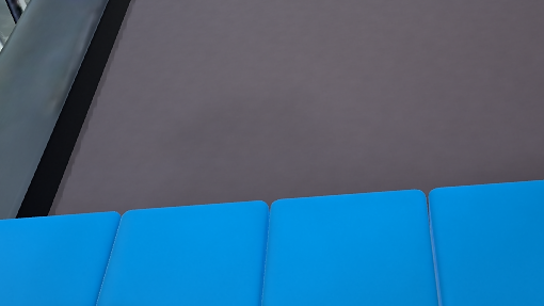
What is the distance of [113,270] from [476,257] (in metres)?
0.080

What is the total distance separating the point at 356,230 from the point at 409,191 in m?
0.017

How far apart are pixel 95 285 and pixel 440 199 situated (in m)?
0.080

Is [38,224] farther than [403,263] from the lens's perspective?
Yes

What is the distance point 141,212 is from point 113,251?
0.041ft

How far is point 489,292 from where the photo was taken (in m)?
0.159

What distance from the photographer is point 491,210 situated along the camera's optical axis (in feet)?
0.577

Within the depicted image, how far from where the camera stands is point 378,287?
165mm

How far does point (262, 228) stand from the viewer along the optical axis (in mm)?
184

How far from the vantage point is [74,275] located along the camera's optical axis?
0.181m

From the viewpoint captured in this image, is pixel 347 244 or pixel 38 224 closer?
pixel 347 244

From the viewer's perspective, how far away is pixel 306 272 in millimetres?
171

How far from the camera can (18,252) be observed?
0.190m

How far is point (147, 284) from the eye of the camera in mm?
176

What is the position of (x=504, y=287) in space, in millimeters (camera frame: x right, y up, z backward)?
(46, -27, -160)

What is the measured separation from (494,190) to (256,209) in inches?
2.15

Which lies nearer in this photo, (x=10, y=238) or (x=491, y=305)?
(x=491, y=305)

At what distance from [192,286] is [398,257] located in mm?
45

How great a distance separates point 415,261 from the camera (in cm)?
16.8

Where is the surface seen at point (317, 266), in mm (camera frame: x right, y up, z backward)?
(10, -24, -172)

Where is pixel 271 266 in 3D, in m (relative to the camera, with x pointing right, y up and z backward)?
(0.000, -0.025, -0.174)
